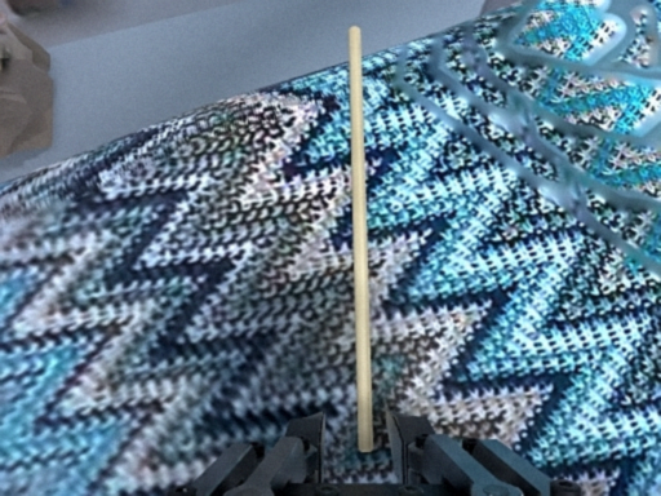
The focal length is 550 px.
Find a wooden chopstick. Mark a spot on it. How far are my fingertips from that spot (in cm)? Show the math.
Where the fingertips would meet: pixel (355, 416), depth ≈ 22.4 cm
Wooden chopstick: pixel (363, 273), depth ≈ 24.1 cm
Forward = object depth - fingertip depth = 24.1 - 22.4 = 1.7 cm
Right of the fingertips ≈ 0.4 cm
Down from the fingertips ≈ -5.8 cm
Distance = sqrt(forward^2 + right^2 + down^2) = sqrt(1.7^2 + 0.4^2 + (-5.8)^2) = 6.1 cm
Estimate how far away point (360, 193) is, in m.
0.249
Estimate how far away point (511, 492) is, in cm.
11.3
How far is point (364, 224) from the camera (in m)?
0.246
